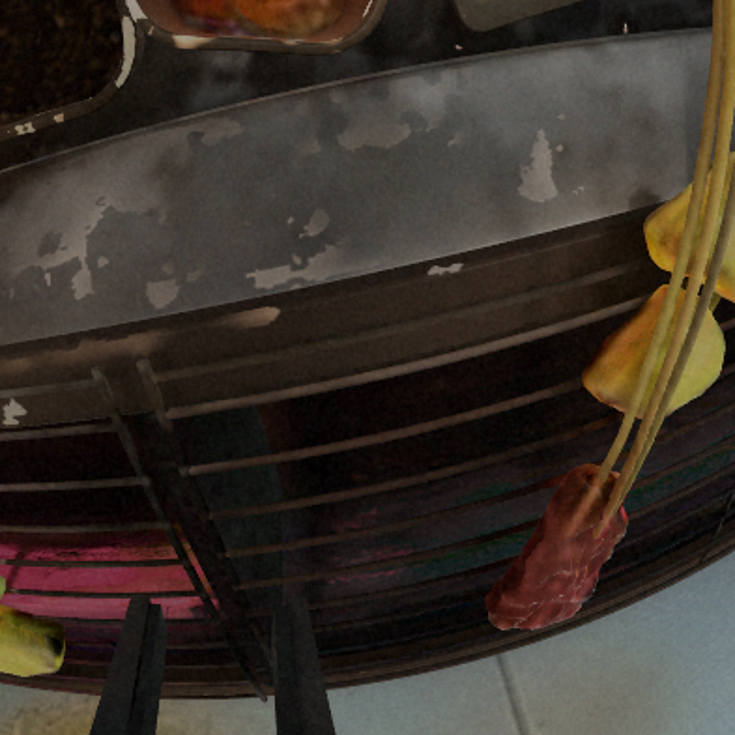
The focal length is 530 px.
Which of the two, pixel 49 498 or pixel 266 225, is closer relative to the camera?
pixel 266 225

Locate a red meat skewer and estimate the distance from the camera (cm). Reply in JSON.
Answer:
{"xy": [588, 515], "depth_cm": 15.4}

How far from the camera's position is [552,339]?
374mm

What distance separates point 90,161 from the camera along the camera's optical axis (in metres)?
0.156

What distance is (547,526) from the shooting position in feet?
0.539

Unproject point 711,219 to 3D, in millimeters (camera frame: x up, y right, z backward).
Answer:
(27, 80, -101)

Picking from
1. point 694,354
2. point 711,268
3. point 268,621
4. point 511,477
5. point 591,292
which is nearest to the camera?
point 711,268

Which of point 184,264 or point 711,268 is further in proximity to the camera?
point 184,264

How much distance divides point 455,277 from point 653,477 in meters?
0.130

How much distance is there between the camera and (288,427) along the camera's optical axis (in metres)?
0.372

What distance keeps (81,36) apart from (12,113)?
0.062 meters

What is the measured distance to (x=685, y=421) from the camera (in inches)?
14.83

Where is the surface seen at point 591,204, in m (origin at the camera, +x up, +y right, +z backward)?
(0.049, 0.077, -0.162)

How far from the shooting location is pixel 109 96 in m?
0.204

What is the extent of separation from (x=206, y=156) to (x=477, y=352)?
0.347ft

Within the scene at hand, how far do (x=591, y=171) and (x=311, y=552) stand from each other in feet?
0.925

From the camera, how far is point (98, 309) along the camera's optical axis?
0.151 metres

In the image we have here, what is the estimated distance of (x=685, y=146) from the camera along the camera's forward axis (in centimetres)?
16.7
